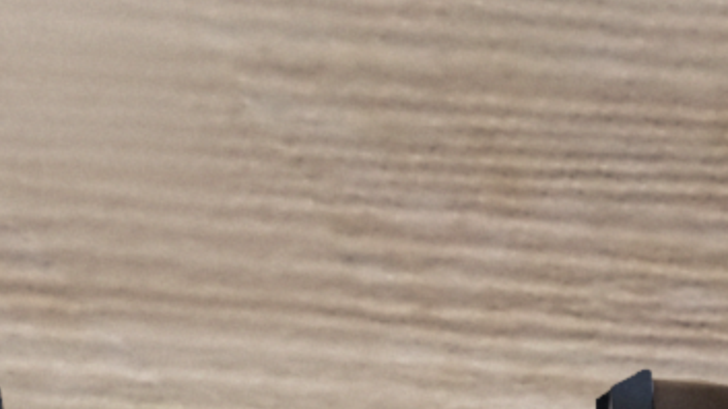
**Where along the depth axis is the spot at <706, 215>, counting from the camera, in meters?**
0.254 m from the camera.

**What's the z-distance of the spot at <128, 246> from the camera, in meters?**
Roughly 0.261 m.

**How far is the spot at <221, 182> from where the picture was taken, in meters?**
It's roughly 0.256 m from the lens.

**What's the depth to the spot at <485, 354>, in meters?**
Around 0.266 m.

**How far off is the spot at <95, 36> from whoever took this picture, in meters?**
The spot at <95, 36> sits about 0.247 m away.

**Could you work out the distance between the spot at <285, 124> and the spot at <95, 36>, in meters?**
Best guess: 0.030 m.

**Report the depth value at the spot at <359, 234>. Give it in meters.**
I'd estimate 0.258 m.

